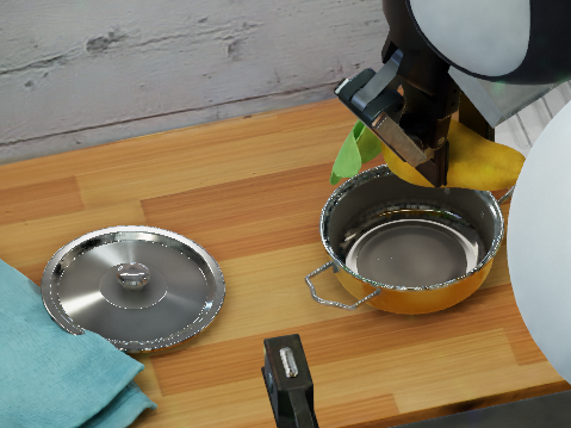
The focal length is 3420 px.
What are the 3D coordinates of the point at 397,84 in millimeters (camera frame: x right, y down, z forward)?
(56, -64, 1698)

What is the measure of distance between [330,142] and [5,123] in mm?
183

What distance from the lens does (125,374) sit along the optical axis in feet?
5.83

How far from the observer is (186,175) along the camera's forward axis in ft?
6.28

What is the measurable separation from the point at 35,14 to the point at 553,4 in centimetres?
48.8

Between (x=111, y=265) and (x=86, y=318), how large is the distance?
0.04 meters

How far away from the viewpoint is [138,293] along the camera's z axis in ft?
6.03

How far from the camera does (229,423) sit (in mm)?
1778

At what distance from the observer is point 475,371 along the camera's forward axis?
1.80 metres

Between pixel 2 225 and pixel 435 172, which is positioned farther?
pixel 2 225

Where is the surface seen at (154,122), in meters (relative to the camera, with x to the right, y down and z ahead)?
(-0.074, -0.052, 1.937)

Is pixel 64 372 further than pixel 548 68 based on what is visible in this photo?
Yes

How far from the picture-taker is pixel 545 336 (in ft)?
3.44

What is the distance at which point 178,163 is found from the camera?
75.69 inches

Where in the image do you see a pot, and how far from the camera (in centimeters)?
(434, 258), 186.0 centimeters

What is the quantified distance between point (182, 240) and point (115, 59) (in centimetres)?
11.2

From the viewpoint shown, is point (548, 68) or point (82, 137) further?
point (82, 137)

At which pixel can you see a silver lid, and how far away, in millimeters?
(155,299), 1834 millimeters

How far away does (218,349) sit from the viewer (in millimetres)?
1817
